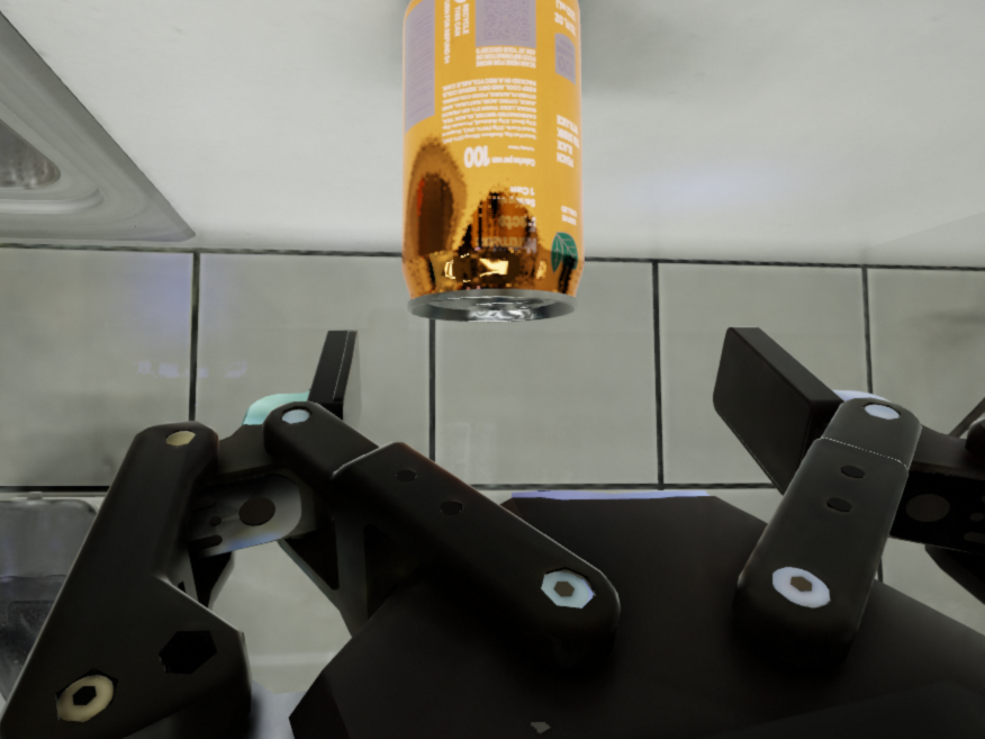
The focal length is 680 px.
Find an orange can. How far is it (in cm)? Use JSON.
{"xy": [459, 249], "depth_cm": 19.1}
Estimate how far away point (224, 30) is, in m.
0.245
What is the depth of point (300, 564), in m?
0.117
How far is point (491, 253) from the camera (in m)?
0.189
